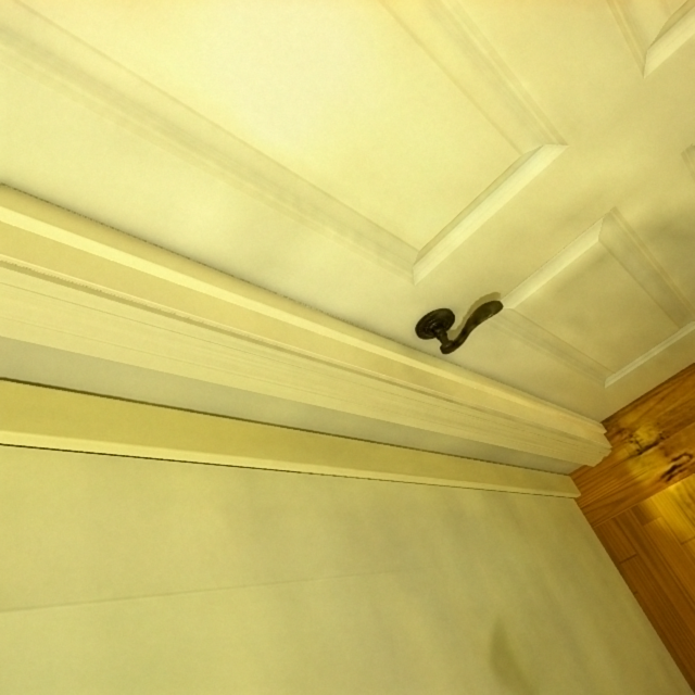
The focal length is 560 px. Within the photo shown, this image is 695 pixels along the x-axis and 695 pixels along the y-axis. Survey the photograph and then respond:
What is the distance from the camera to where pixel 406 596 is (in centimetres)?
76.3

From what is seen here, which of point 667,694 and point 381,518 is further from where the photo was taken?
point 667,694

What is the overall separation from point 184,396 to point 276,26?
398 mm

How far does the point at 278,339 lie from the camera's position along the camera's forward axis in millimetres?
636

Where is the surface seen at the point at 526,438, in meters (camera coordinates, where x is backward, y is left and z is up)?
(-1.154, -0.371, -0.188)

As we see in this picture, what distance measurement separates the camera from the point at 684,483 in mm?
1367

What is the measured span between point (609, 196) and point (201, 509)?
2.172 ft

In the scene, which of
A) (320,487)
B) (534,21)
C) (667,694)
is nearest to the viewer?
(534,21)

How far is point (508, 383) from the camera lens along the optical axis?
1122mm

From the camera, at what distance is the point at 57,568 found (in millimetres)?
468

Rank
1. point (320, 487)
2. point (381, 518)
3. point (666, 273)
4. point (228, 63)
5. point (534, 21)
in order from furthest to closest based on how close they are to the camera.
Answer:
point (666, 273)
point (381, 518)
point (320, 487)
point (534, 21)
point (228, 63)

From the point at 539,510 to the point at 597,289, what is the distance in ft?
1.927

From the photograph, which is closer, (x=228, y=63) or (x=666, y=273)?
(x=228, y=63)

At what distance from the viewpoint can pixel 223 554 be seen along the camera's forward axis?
595mm

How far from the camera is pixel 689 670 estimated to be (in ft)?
4.193

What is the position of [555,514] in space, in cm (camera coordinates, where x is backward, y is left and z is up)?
(-134.9, -50.4, -40.4)

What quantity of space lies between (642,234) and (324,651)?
74.4cm

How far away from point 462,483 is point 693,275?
0.578m

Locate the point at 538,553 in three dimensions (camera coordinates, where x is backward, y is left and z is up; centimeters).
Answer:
(-114.2, -39.1, -42.3)

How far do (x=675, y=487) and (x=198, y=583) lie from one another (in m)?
1.273

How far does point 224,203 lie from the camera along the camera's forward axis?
553mm

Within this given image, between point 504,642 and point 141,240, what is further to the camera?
point 504,642

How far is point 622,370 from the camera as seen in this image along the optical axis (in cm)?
130.2
